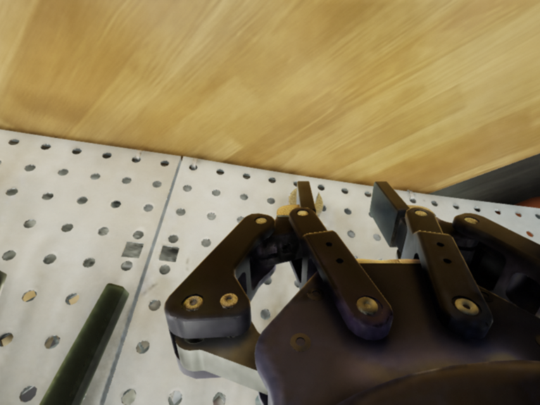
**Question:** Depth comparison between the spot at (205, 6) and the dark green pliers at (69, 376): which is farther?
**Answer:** The spot at (205, 6).

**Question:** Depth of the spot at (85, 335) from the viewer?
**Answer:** 14.6 centimetres.

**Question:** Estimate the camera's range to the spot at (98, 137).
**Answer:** 25.9 centimetres.

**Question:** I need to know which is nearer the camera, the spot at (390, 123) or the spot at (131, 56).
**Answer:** The spot at (131, 56).

